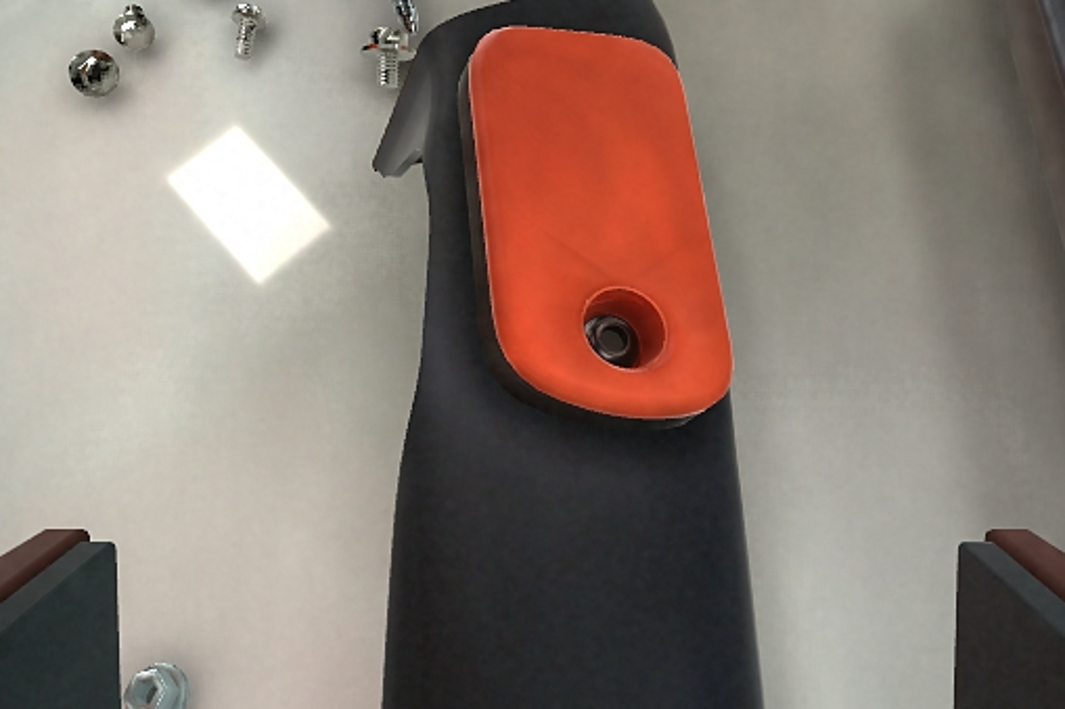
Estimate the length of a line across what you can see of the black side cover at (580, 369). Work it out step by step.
Real size ~ 5.1 cm
Edge pixels: (418, 372), (733, 368)
Apparent size = sqrt((733 - 418)**2 + (372 - 368)**2) = 315 px
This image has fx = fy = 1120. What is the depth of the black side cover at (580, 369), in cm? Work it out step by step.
Depth = focal length * real size / apparent size = 1120 * 5.1 / 315 = 18.1 cm
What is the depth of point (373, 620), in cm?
23.1
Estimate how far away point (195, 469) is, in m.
0.257
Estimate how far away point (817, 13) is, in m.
0.292
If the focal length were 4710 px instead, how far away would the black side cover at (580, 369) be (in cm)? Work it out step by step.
Depth = focal length * real size / apparent size = 4710 * 5.1 / 315 = 76.3 cm
